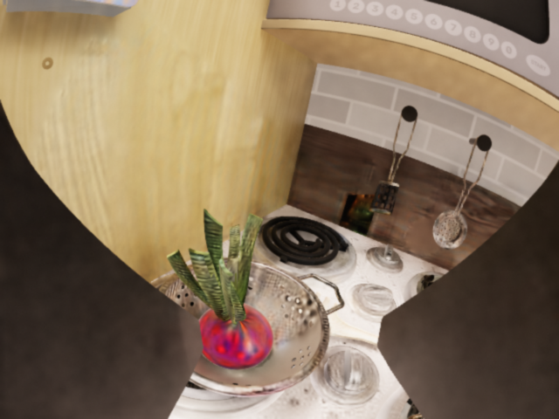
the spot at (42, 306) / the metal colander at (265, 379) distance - 12.4 centimetres.
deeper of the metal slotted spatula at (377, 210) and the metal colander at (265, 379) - The metal slotted spatula.
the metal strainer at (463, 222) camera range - 24.3 centimetres.
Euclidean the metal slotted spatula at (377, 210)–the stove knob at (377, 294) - 11.2 centimetres.
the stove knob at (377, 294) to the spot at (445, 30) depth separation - 9.5 centimetres.
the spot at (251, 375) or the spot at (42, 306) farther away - The spot at (251, 375).
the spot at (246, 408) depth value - 11.1 centimetres.
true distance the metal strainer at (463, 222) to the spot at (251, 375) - 27.8 centimetres.
